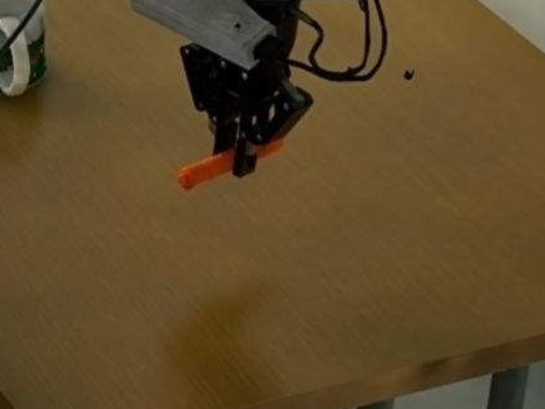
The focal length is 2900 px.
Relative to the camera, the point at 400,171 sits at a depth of 2.7 m.
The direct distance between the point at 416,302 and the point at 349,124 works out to 0.3 m.
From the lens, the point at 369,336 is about 2.4 m away.
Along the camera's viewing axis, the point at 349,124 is 2.8 m out.
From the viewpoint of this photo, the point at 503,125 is 2.8 m away.
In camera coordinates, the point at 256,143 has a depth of 2.5 m.
